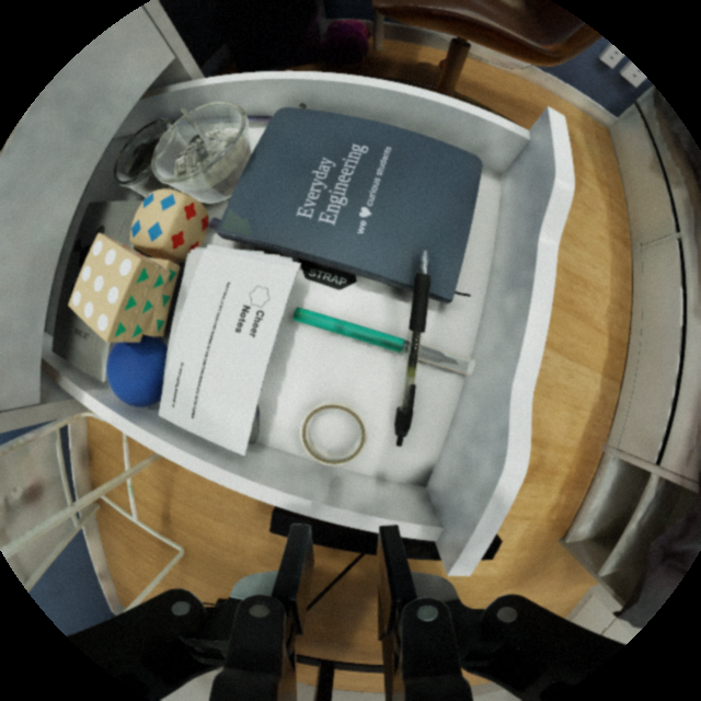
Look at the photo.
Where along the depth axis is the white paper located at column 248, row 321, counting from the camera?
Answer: 6.8 inches
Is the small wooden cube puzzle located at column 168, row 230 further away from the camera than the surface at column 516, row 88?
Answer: no
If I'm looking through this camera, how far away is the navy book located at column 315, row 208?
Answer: 7.0 inches
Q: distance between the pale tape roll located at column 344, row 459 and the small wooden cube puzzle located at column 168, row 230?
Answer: 8.2 inches
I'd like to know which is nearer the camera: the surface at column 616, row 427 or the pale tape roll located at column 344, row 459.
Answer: the pale tape roll located at column 344, row 459
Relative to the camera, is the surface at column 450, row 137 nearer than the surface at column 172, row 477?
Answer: yes
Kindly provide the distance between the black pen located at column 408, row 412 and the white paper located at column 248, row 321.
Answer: 4.9 inches
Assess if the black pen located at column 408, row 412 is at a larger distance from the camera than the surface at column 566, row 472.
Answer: no
